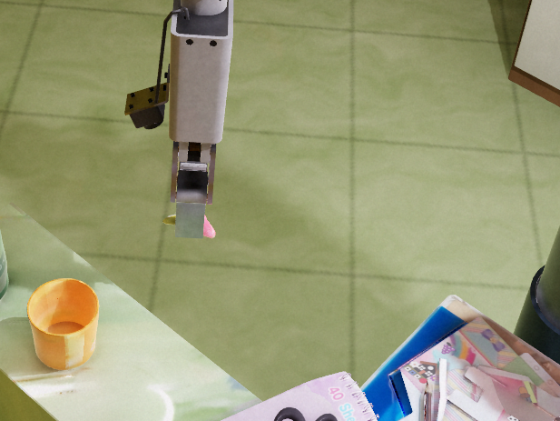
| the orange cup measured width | 5.3 cm |
